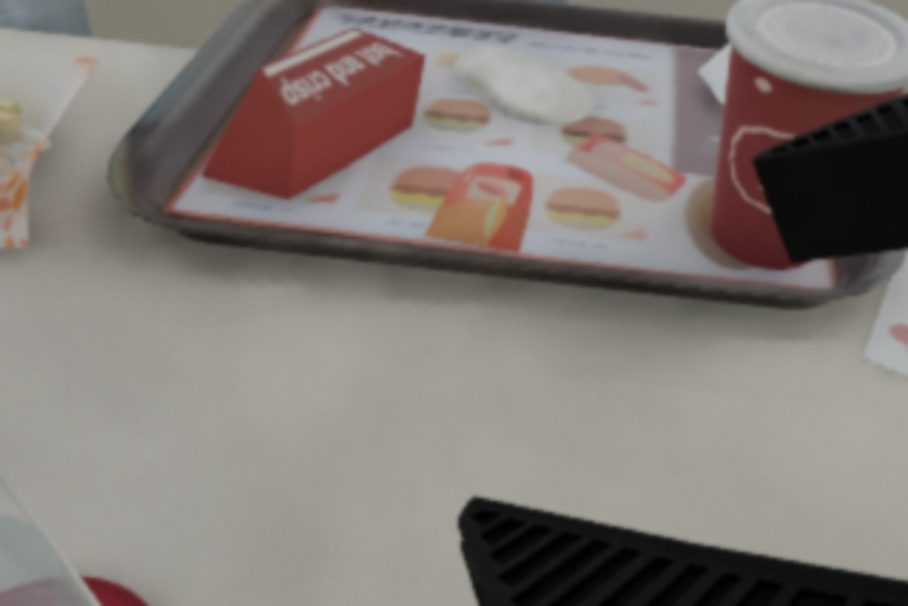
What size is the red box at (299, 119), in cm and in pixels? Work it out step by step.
True size ≈ 14.6 cm
Edges: (202, 174), (418, 52)
Size in the image = sqrt((418 - 202)^2 + (174 - 52)^2) = 248 px
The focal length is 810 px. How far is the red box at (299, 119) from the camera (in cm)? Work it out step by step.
Depth = focal length * true size / size in the image = 810 * 14.6 / 248 = 47.7 cm
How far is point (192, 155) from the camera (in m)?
0.473
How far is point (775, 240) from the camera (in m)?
0.419
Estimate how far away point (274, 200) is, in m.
0.449
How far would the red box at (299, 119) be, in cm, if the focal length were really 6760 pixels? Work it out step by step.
Depth = focal length * true size / size in the image = 6760 * 14.6 / 248 = 398.0 cm
